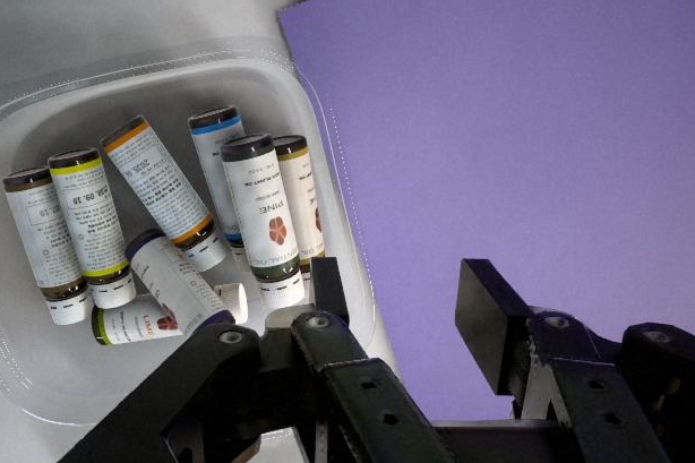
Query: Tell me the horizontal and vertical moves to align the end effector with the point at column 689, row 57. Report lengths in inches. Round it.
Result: 6 to the right; 2 up
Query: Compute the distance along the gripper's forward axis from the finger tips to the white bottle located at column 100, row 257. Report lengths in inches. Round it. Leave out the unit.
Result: 4
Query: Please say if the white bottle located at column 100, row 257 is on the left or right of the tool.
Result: left
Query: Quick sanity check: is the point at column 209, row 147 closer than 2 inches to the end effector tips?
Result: No.
